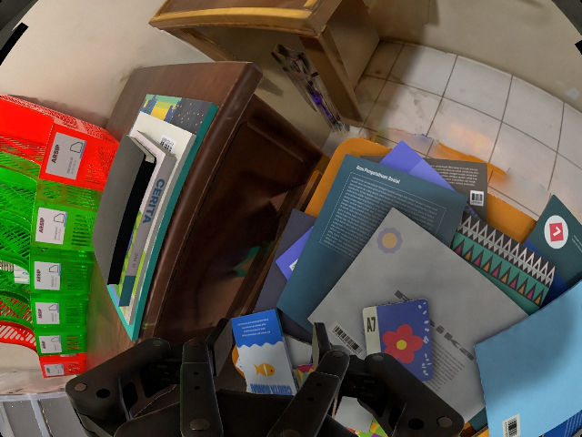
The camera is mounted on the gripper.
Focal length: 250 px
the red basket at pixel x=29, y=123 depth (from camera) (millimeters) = 288
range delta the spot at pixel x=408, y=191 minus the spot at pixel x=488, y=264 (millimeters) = 62
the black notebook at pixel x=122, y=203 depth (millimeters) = 192
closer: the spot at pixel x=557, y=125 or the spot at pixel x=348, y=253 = spot at pixel x=348, y=253
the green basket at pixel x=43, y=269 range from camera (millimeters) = 263
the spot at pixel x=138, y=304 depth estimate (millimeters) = 215
